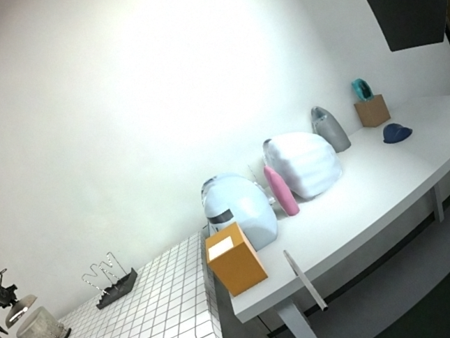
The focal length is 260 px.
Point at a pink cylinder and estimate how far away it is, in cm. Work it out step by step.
Pixel: (279, 193)
Edge pixels: (266, 165), (294, 215)
Span in the image = sqrt((294 - 266)^2 + (215 - 165)^2) = 57 px
Physical span: about 16.6 cm
Distance = focal length * physical span / span in the image = 260 * 16.6 / 57 = 75.7 cm
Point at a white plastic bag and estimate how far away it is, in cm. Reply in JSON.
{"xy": [315, 170], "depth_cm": 75.3}
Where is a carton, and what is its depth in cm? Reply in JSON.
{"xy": [379, 116], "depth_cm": 99.6}
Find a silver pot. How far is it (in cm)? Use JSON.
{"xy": [41, 323], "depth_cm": 71.6}
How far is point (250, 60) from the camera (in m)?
0.93
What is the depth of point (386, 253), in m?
1.33
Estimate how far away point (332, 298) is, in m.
1.32
